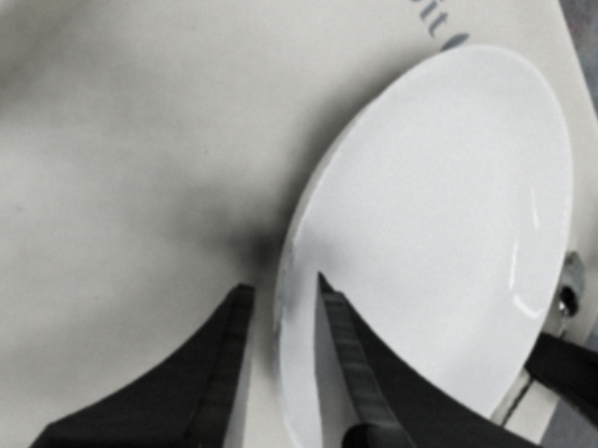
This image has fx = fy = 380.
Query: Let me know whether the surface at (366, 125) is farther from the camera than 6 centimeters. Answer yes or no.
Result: yes
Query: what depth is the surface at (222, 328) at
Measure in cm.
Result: From the lens, the surface at (222, 328) is about 9.4 centimeters away.
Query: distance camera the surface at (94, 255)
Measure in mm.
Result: The surface at (94, 255) sits 107 millimeters from the camera.
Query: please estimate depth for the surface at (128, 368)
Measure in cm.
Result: The surface at (128, 368) appears at a camera distance of 12.5 centimeters.
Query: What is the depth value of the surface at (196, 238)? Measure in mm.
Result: Seen from the camera, the surface at (196, 238) lies at a depth of 122 millimeters.
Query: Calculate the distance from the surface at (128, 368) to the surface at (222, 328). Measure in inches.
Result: The estimated distance from the surface at (222, 328) to the surface at (128, 368) is 2.0 inches.
